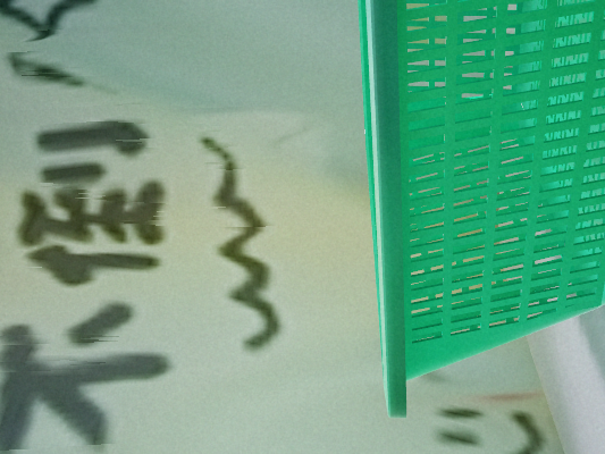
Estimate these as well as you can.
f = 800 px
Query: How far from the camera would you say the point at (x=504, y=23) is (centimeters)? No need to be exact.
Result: 27
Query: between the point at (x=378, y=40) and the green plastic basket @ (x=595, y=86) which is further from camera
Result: green plastic basket @ (x=595, y=86)
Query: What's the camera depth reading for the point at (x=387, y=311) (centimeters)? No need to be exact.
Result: 31
